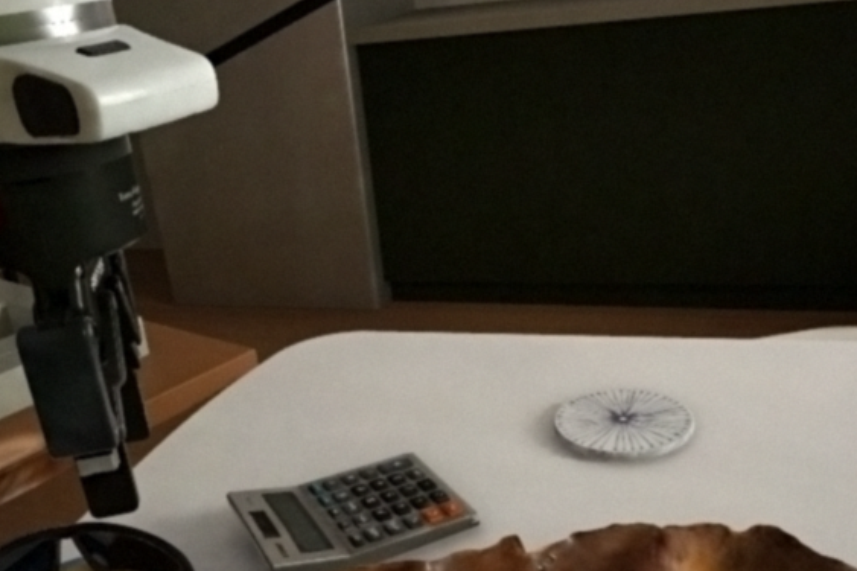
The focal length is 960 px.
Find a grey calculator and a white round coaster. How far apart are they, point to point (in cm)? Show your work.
Grey calculator: at (390, 501), depth ≈ 63.4 cm
White round coaster: at (609, 434), depth ≈ 70.0 cm
Offset in the image plane ≈ 16.2 cm
Depth offset = 70.0 − 63.4 = 6.6 cm
Total distance = √(offset in the image plane² + depth offset²) = √(16.2² + 6.6²) = 17.5 cm
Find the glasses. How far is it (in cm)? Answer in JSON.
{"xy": [6, 564], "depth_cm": 54.7}
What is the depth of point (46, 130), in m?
0.36
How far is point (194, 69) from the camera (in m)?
0.38
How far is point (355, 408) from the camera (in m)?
0.80
